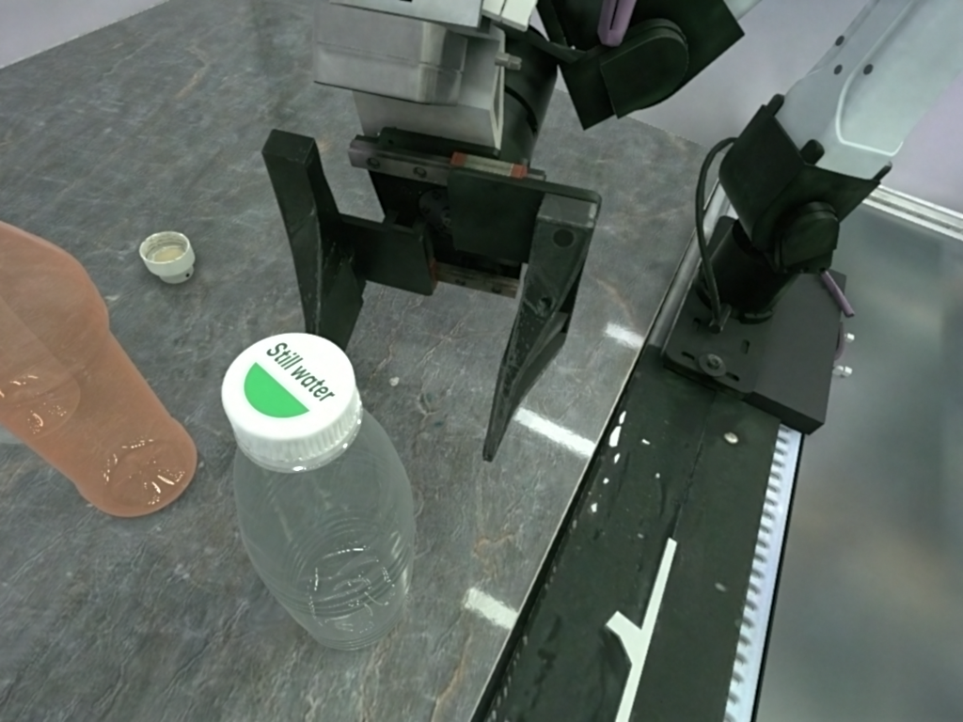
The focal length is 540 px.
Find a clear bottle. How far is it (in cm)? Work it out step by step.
Location: (328, 545)
Opposite edges: (247, 553), (412, 500)
Span in the image = sqrt((412 - 247)^2 + (553 - 500)^2) = 173 px
Actual span: about 5.7 cm
Depth = focal length * actual span / span in the image = 540 * 5.7 / 173 = 17.8 cm
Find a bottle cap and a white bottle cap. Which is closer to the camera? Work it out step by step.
Bottle cap: at (170, 260), depth: about 42.1 cm
White bottle cap: at (284, 405), depth: about 12.8 cm
Depths: 12.8 < 42.1
Closer: white bottle cap
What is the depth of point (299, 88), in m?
0.604
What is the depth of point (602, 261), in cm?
49.8
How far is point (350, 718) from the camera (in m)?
0.279
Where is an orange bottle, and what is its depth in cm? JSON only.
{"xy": [60, 368], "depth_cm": 21.0}
